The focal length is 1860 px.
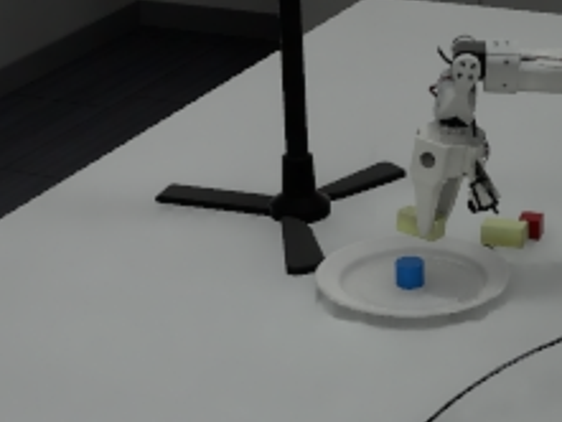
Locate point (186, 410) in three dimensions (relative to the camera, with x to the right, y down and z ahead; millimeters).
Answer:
(-74, 158, 1470)

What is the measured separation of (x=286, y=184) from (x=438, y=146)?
247 mm

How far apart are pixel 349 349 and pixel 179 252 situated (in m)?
0.263

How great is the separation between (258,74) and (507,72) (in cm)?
68.7

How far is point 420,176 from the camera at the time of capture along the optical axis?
161.4 cm

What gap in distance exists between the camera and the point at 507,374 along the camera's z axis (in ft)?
4.919

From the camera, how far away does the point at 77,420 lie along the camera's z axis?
1.464 metres

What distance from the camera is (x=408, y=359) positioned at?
1.532 metres

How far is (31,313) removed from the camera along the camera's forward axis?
1647 millimetres

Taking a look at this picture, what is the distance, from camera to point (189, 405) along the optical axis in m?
1.478

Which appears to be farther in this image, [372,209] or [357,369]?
[372,209]

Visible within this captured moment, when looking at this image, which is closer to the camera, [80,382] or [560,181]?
[80,382]

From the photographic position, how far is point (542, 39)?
2291 mm

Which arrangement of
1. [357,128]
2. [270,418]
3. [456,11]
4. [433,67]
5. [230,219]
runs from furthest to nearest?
[456,11], [433,67], [357,128], [230,219], [270,418]

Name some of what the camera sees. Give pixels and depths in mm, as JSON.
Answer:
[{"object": "pale yellow block", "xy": [517, 230], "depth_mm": 1718}, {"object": "white dish", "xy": [372, 270], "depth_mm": 1692}]

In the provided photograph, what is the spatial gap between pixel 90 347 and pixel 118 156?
0.451m

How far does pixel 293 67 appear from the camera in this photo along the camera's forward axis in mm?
1759

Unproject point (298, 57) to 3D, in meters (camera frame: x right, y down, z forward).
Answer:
(0.017, -0.145, 1.757)
